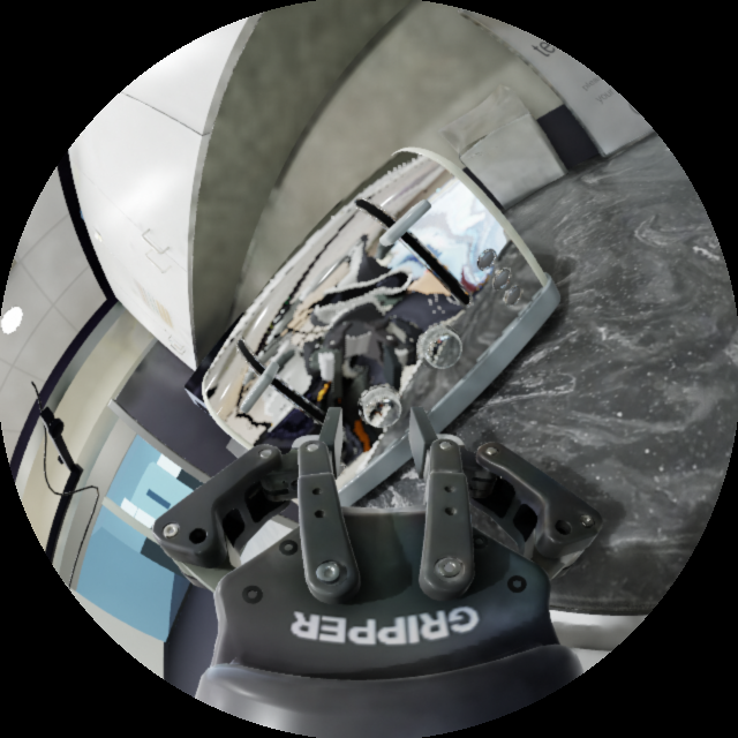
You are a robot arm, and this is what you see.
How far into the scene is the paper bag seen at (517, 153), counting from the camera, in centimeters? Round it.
28 cm
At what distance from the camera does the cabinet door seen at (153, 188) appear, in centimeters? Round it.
31 cm
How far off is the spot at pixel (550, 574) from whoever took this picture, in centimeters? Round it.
4 cm
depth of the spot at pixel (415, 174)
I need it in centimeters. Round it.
13 cm
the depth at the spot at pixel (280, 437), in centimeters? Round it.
17 cm
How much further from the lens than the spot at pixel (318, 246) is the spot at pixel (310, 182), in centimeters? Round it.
39 cm
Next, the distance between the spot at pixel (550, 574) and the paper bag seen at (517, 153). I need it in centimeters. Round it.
53 cm
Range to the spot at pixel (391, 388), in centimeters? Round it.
17 cm
